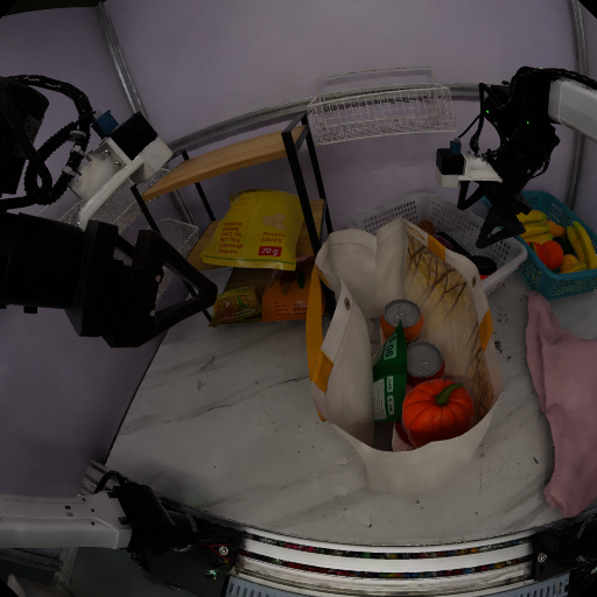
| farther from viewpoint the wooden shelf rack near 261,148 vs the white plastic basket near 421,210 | white plastic basket |
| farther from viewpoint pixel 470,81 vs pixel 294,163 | pixel 470,81 |
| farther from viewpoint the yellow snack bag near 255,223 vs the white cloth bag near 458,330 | yellow snack bag |
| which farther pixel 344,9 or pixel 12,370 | pixel 344,9 |
